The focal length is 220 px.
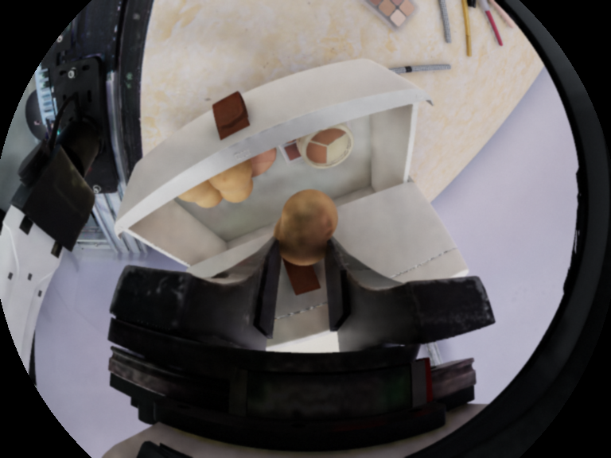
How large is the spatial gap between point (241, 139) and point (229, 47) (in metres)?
0.158

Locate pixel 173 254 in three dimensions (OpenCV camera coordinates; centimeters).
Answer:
(-13.0, 2.5, 18.4)

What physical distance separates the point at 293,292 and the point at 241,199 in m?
0.094

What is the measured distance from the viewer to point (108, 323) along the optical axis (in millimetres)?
273

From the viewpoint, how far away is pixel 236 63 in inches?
7.10

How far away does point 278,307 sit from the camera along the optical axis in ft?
0.524

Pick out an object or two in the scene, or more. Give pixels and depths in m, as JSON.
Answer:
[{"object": "tan sponge", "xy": [306, 246], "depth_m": 0.126}]

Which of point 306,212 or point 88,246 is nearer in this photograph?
point 306,212

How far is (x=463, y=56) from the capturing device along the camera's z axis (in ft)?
0.659

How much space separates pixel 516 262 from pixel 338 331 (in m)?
0.553

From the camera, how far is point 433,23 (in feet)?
0.521

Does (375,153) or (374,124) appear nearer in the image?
(374,124)

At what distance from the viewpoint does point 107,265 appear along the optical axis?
0.333m

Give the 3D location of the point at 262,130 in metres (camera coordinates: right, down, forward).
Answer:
(-0.024, -0.055, 0.110)

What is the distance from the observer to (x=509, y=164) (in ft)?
1.160

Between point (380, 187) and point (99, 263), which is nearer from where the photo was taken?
point (380, 187)

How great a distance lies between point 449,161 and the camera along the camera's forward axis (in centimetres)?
43.3

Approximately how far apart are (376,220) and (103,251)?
1.836ft
